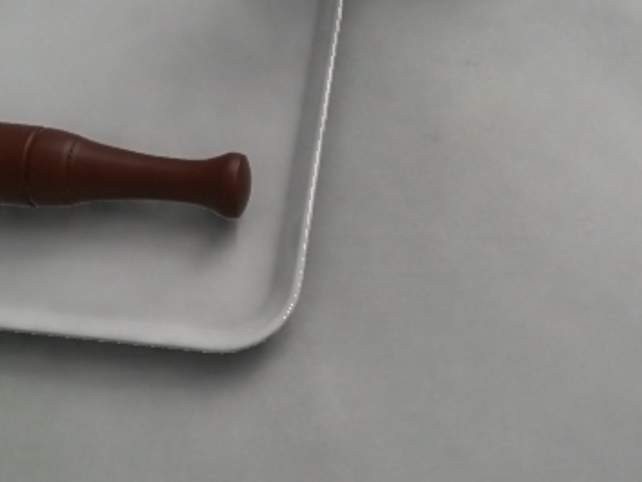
the reddish-brown pestle at (57, 159) depth value: 29.1 centimetres.
depth order point (40, 110) vs point (528, 339) - farther: Point (40, 110).
point (482, 455) distance from lens: 27.0 centimetres.
point (548, 66) → the reddish-brown pestle at (57, 159) length: 21.1 centimetres.
estimated depth of point (561, 71): 35.3 centimetres.
point (528, 339) / point (266, 2) distance: 19.3 centimetres.
depth to point (604, 168): 32.6 centimetres.
camera-to-point (548, 66) distance: 35.4 centimetres.
